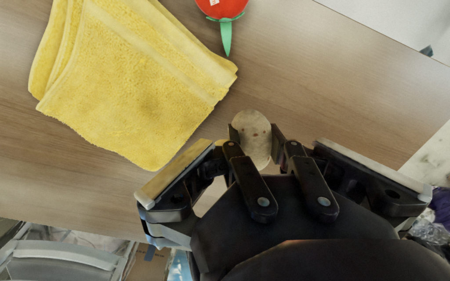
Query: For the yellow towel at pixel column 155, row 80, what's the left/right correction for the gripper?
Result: Left 0.097 metres
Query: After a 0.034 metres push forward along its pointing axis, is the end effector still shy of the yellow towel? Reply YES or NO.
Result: YES
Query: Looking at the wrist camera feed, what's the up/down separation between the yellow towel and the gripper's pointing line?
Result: Up 0.039 metres
